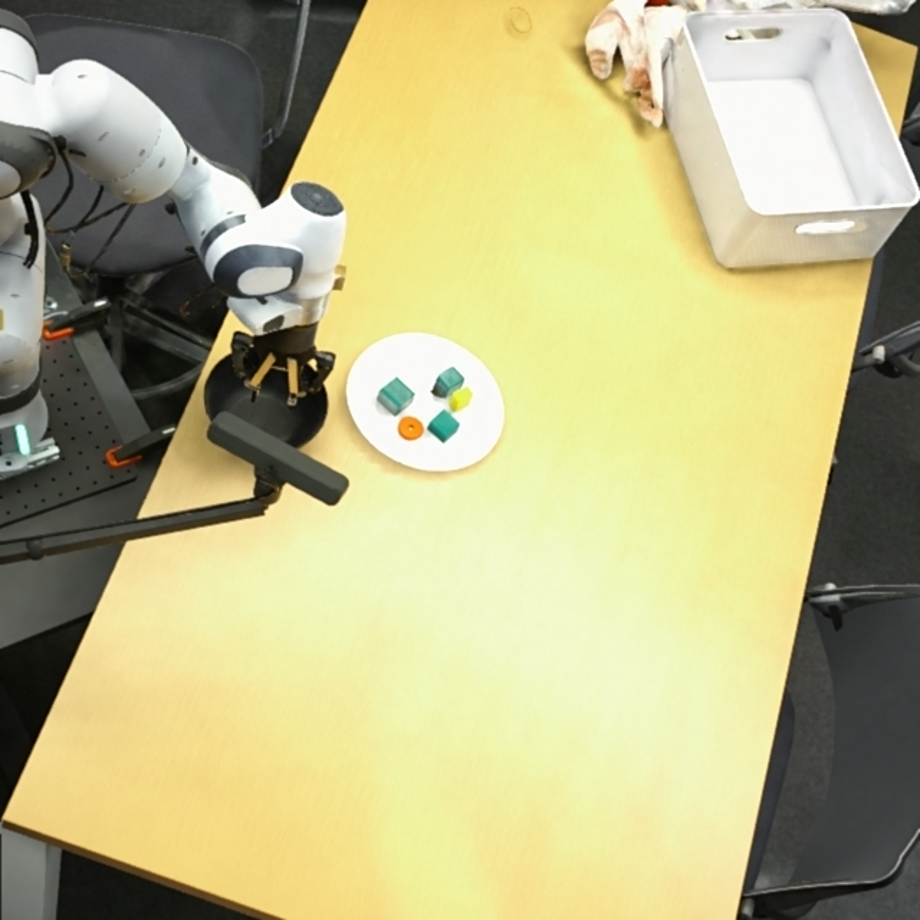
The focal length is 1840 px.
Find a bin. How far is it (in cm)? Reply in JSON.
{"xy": [741, 134], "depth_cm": 302.9}
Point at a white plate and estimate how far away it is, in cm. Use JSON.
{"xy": [476, 430], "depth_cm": 263.6}
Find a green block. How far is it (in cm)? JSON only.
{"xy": [397, 396], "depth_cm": 260.7}
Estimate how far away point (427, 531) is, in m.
2.54
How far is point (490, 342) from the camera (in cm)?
272.3
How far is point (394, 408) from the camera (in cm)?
260.6
